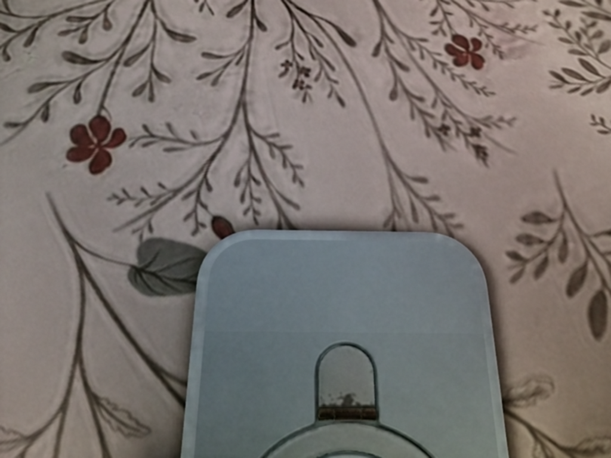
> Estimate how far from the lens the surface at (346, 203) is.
Its depth is about 0.136 metres.
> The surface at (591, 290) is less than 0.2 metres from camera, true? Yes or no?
Yes
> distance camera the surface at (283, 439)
The depth is 0.103 metres.
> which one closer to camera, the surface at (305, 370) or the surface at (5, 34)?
The closer one is the surface at (305, 370).
